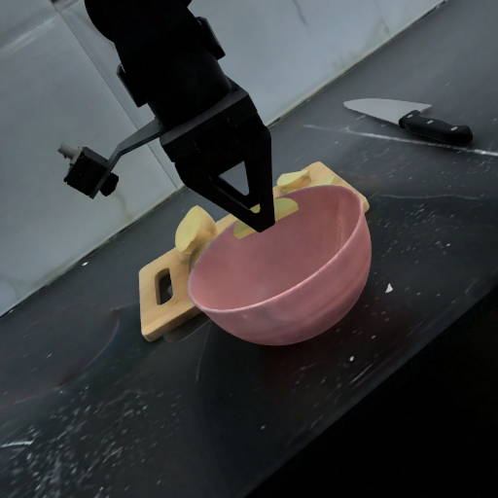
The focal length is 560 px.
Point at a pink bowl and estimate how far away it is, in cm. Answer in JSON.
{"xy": [310, 248], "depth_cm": 49.4}
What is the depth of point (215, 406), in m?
0.427
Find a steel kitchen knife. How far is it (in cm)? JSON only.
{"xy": [397, 113], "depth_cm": 68.3}
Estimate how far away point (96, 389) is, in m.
0.536
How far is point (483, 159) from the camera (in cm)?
51.5
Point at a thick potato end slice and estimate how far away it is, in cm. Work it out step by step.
Position in the image: (300, 179)
Endpoints: (278, 185), (311, 177)
Size in pixels = √((311 - 278)² + (185 - 177)²) = 34 px
Real size ≈ 3.9 cm
Depth = focal length × real size / size in pixels = 560 × 3.9 / 34 = 64.2 cm
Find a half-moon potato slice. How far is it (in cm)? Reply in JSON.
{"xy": [289, 207], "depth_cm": 42.2}
